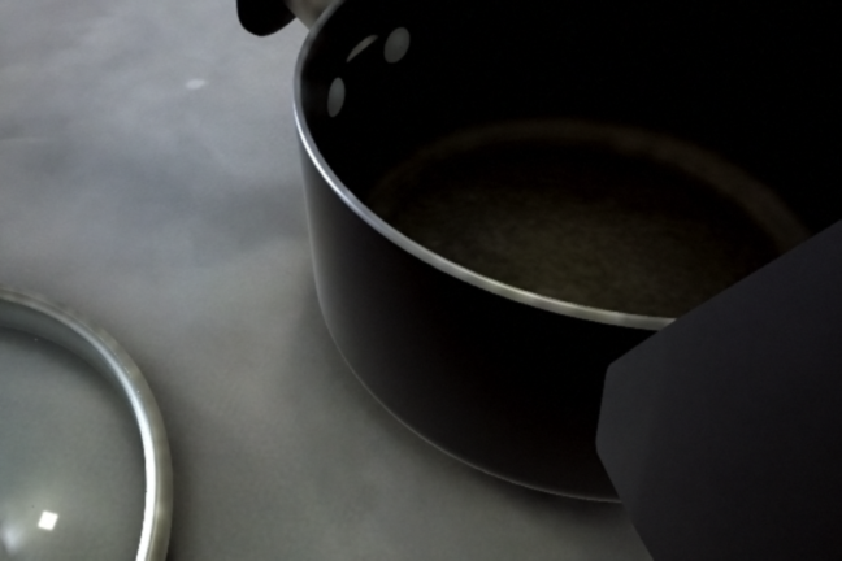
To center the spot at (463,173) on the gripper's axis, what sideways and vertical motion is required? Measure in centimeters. Right: 5.0 cm; down: 2.7 cm
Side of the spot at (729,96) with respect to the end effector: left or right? Right
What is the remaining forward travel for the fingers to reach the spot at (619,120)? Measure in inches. 8.2 in
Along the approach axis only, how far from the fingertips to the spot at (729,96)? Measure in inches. 7.3 in
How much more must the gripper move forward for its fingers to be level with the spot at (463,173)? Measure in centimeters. 19.6 cm
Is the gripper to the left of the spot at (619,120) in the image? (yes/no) Yes
